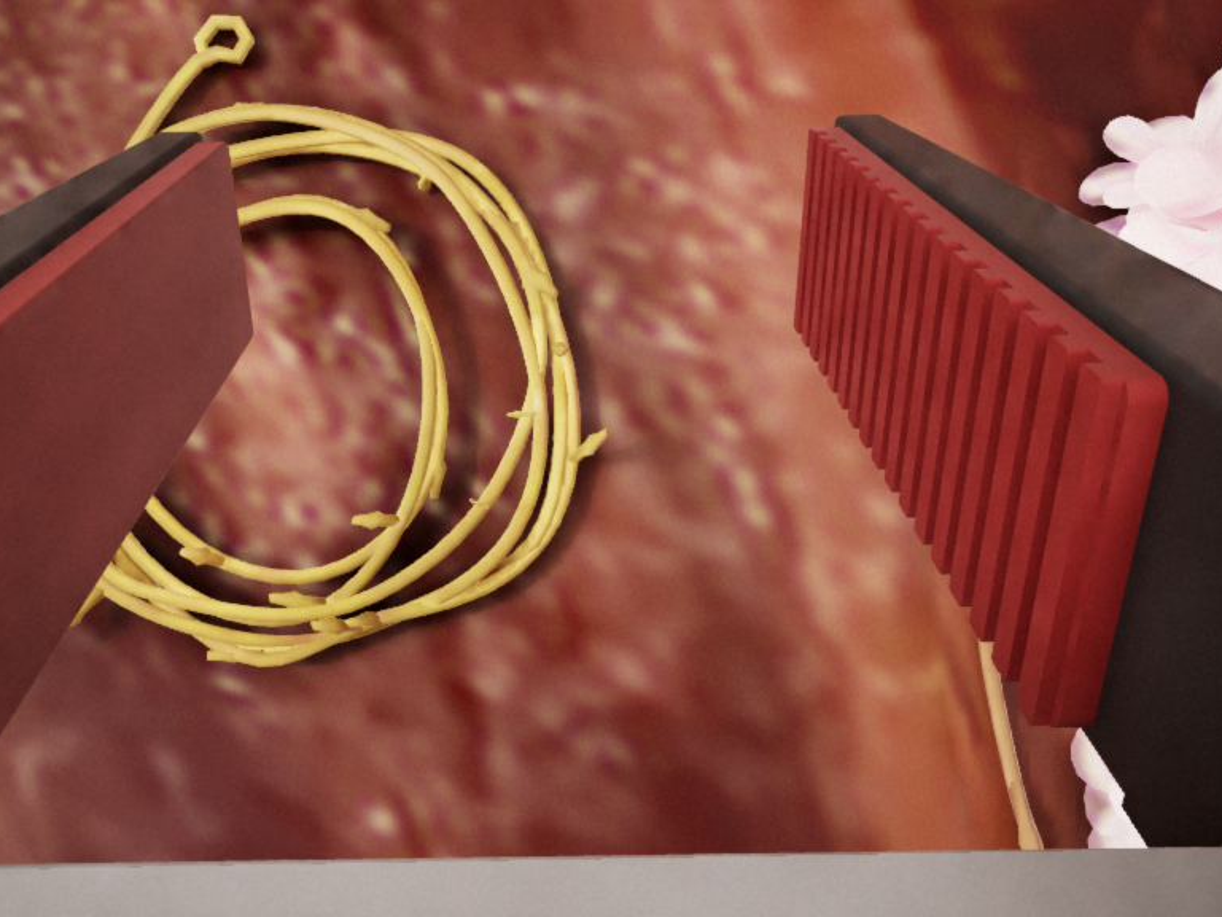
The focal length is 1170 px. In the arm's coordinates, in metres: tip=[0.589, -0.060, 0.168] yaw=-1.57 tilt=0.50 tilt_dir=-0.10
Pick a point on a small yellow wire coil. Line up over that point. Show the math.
Small yellow wire coil: at (261, 648)
Where the gripper would land: (500, 377)
Offset right in the image ≈ -0.051 m
Offset up in the image ≈ -0.058 m
Image right, in the arm's axes = (cos(yaw), sin(yaw)) = (cos(-1.57), sin(-1.57)) = (0.001, -1.000)
Image up, in the arm's axes = (-sin(yaw), cos(yaw)) = (1.000, 0.001)
Move = offset right × image right + offset up × image up = -0.051 × (0.001, -1.000) + (-0.058) × (1.000, 0.001) = (-0.058, 0.051) m
New position = tip + move = (0.589, -0.060) + (-0.058, 0.051) = (0.531, -0.009) m
Distance to move = √((-0.058)² + 0.051²) = 0.077 m
Lined up before the move (within 0.02 m)? 0.077 ≥ 0.02, so no
